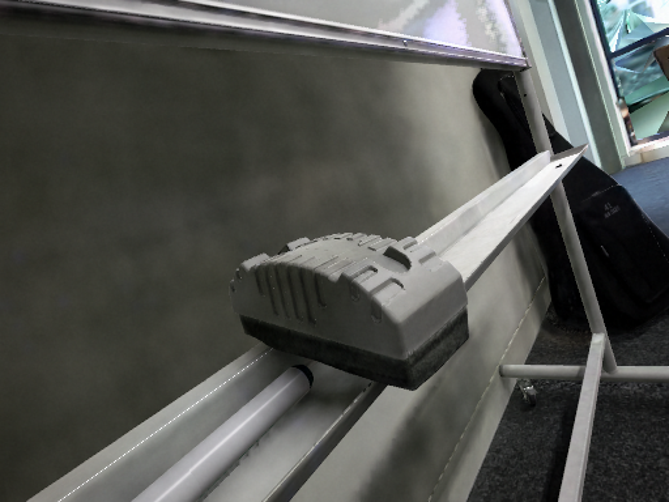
Depth-wise, the point at 75,331 or the whiteboard eraser at 353,318: which comes first?
=> Looks like the whiteboard eraser at 353,318.
From where the camera sits, does the marker at 217,460 lie nearer than the point at 468,133?
=> yep
Tell me the distance from the viewpoint to the point at 65,102. A rough figure will do.
=> Somewhere near 45 cm.
